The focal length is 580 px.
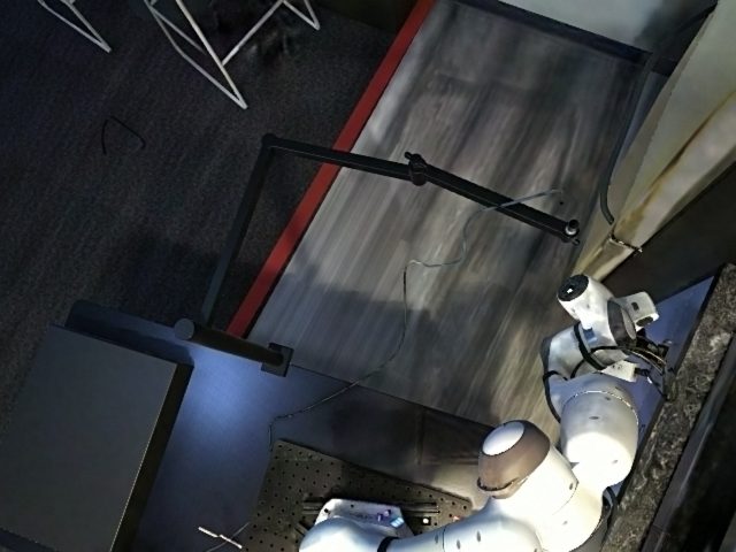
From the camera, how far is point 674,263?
1353 millimetres

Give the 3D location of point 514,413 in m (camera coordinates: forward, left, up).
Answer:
(1.985, -0.506, -0.474)

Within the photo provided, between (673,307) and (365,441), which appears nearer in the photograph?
(365,441)

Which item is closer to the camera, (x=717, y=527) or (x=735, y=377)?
(x=717, y=527)

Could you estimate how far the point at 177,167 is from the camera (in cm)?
240.8

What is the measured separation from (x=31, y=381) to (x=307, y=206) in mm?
1190

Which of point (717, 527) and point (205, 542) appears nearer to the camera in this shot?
point (717, 527)

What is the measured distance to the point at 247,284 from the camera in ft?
7.355

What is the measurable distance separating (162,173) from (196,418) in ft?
4.482

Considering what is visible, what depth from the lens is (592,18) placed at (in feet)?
6.864

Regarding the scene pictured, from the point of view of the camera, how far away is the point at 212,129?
242.4cm

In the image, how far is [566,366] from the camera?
109.8 centimetres

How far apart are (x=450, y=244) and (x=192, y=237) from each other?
103.2 cm

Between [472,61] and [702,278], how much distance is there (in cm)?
134.3

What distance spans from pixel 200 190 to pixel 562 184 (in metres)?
1.432

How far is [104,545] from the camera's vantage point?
1.247 meters

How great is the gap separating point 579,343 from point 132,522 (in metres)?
1.047

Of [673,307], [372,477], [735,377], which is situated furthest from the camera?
[673,307]

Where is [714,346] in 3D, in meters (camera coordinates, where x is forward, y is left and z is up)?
(1.173, -0.707, -0.144)

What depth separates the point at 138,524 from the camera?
4.355ft

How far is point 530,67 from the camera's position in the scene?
226.6 centimetres

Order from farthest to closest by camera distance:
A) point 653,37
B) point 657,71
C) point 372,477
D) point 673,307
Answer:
point 657,71 → point 653,37 → point 673,307 → point 372,477

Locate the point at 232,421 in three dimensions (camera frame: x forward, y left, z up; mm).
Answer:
(1363, 320, -345)
